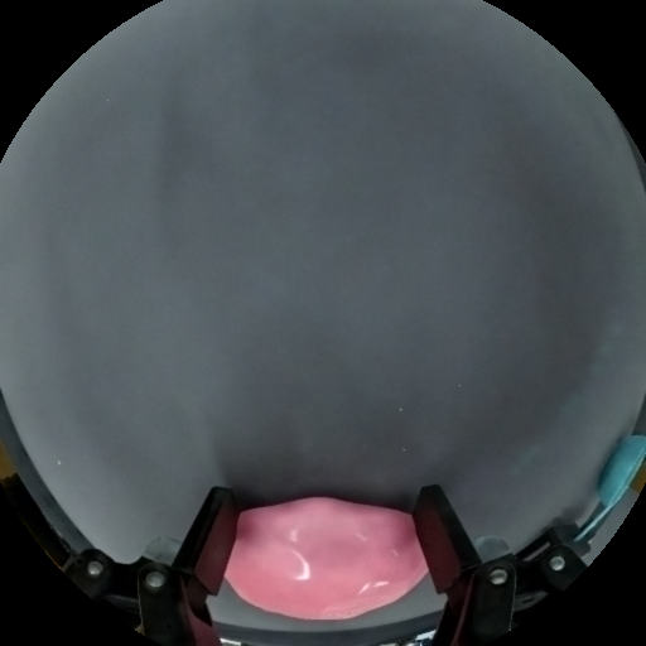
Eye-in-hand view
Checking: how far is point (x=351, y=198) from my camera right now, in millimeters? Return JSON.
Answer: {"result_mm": 62}
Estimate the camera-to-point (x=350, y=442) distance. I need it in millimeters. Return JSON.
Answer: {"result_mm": 72}
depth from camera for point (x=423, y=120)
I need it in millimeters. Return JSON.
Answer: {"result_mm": 57}
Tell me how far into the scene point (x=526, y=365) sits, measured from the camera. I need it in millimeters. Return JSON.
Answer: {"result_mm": 70}
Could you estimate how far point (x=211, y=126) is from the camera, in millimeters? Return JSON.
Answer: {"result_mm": 57}
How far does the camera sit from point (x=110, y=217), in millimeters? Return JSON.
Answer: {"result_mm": 60}
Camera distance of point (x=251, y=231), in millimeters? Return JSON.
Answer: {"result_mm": 63}
